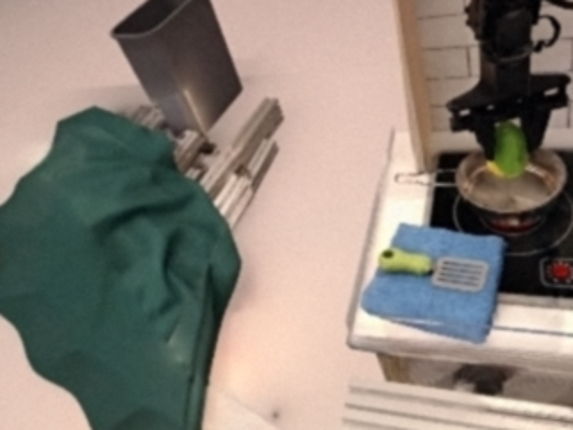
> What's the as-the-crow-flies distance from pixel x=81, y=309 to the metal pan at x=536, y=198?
0.95 meters
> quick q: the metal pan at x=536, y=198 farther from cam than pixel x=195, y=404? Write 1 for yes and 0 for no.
0
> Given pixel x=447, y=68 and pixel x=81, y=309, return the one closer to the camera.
pixel x=447, y=68
